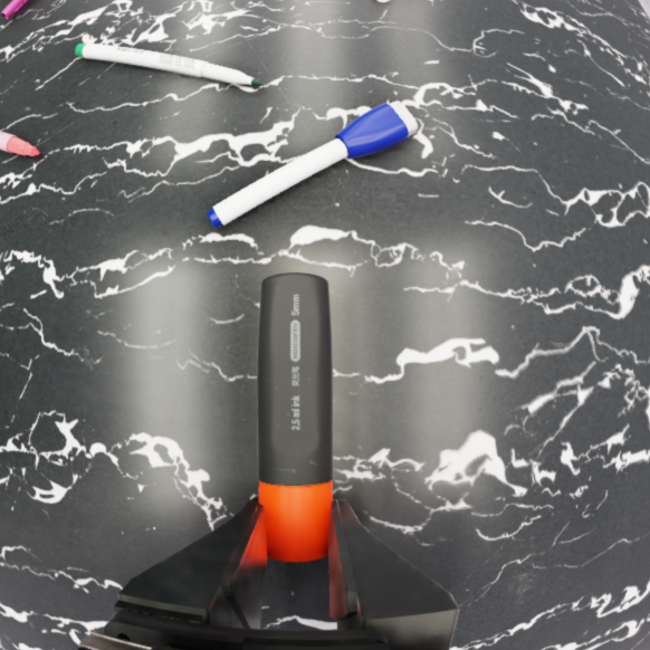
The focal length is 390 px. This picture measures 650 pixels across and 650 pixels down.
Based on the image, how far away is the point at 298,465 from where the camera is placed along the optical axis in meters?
0.129

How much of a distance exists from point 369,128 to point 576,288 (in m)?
0.141

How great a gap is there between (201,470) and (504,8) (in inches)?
14.04

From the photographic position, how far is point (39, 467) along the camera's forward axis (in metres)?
0.163

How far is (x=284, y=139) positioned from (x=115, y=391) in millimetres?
150

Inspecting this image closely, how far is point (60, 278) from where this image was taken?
6.73 inches

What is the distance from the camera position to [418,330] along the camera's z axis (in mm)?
180

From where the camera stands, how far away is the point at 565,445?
0.182 m

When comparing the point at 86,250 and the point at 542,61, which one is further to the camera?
the point at 542,61

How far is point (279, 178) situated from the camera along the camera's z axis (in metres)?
0.170

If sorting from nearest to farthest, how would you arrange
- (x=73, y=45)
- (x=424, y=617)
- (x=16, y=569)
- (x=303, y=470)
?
(x=424, y=617) → (x=303, y=470) → (x=16, y=569) → (x=73, y=45)

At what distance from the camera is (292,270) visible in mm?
178

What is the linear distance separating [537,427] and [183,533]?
0.187 metres

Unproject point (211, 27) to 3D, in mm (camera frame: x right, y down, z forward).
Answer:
(-68, -182, 186)

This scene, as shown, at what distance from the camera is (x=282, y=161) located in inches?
7.16

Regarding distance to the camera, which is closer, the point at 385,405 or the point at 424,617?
the point at 424,617

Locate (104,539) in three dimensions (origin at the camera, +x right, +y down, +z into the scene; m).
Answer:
(-0.115, 0.114, 0.163)
